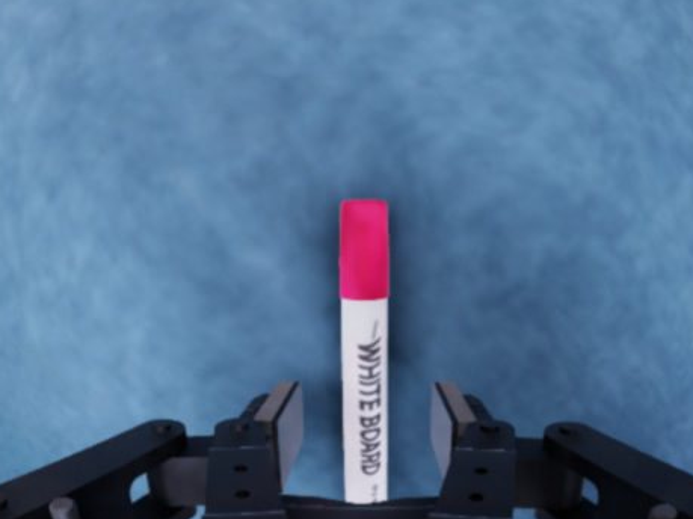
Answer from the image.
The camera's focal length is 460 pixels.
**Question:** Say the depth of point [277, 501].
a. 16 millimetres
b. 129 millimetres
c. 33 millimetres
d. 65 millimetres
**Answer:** d.

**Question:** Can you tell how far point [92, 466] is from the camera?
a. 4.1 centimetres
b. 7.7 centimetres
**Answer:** b.

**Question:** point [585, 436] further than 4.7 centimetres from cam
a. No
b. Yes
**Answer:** b.

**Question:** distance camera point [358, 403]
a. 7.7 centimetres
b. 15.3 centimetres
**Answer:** b.

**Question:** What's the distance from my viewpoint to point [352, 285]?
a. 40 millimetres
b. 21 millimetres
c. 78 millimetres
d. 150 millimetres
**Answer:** d.

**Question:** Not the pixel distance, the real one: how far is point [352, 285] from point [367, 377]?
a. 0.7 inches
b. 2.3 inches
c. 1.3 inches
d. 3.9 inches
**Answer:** c.

